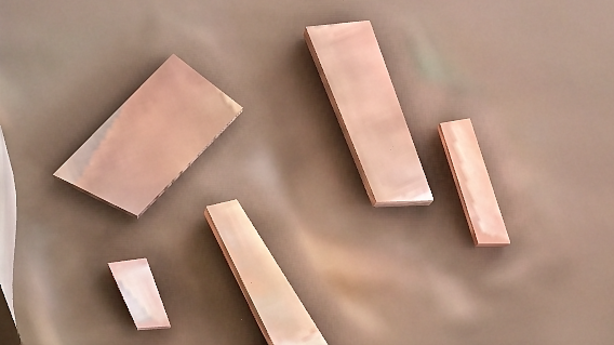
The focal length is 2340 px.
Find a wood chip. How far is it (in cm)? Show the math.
Pixel: (338, 58)
Endpoints: (335, 23), (400, 206)
Size in pixels = √((400 − 335)² + (206 − 23)²) = 194 px
Real size ≈ 4.3 cm
Distance = focal length × real size ÷ size in pixels = 2340 × 4.3 ÷ 194 = 51.9 cm
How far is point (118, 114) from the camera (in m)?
0.505
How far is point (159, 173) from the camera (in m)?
0.503
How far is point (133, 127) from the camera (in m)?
0.505
